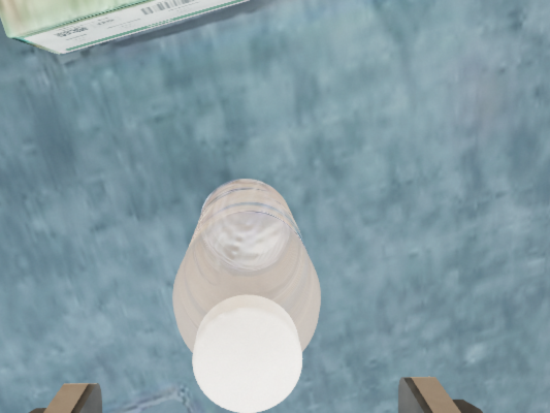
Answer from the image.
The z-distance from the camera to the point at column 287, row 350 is 0.20 m.
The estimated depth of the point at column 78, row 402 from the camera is 0.13 m.
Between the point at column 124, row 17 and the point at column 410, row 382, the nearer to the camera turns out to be the point at column 410, row 382.
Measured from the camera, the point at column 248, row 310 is 0.19 m away.
